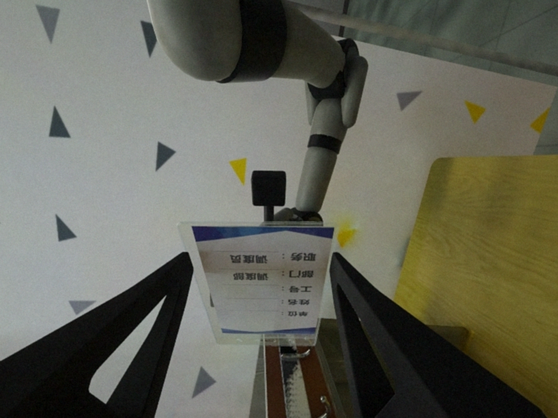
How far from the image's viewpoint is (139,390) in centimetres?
8.1

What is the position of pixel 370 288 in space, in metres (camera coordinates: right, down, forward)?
(0.033, 0.029, 0.078)

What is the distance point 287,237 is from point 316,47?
0.283 meters

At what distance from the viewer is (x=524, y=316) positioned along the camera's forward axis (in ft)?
1.144

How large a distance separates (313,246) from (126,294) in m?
0.077

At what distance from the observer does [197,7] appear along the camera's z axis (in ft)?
0.532

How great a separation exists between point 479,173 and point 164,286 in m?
0.593

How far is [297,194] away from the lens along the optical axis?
422 mm

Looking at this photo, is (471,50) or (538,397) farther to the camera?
(471,50)

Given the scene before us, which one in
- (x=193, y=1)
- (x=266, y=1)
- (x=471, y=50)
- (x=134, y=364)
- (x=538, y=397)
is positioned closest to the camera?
(x=134, y=364)

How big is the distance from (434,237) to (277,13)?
0.570 m

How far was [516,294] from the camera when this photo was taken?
1.192 feet

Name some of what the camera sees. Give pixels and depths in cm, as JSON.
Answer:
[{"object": "white id card", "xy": [234, 277], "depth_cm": 12.0}]

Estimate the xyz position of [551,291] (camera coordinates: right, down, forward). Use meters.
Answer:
(0.406, 0.123, 0.322)

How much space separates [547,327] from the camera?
0.322 metres

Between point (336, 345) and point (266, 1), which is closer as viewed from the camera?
point (266, 1)

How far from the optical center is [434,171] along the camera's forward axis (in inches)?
22.06

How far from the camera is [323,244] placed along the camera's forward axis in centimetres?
10.6
